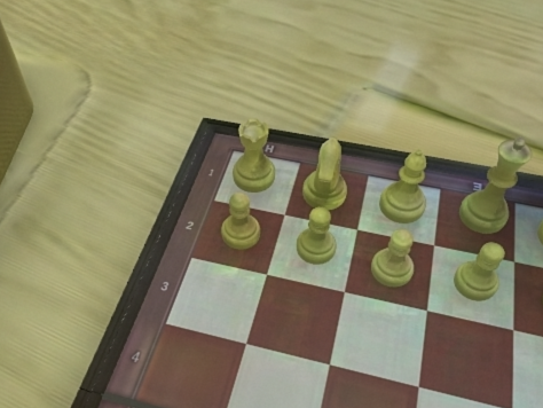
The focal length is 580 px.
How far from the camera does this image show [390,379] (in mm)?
167

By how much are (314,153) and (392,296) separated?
0.066 metres

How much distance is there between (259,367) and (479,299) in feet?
0.235

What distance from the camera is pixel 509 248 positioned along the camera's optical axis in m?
0.198

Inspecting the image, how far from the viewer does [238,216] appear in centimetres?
18.6

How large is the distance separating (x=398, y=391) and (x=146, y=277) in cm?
8.5

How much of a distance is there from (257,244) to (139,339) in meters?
0.051

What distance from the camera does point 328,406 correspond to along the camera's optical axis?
162 mm

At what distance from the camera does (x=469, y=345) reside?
175 millimetres

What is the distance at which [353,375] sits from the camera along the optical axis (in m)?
0.168

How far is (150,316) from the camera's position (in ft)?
0.584

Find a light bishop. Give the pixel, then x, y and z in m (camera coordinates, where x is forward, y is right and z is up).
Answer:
(411,203), at (0.199, 0.047, 0.000)

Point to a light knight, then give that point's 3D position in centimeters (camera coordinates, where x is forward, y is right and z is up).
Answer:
(328, 196), at (20.2, 1.9, 0.2)

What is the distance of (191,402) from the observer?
0.529 ft

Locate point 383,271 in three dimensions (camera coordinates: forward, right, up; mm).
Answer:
(185, 35, -21)

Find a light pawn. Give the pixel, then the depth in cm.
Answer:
[482,283], 18.1 cm

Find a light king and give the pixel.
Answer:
[475, 216]

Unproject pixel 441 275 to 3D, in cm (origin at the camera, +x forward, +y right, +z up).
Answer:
(19.0, 5.5, -2.3)
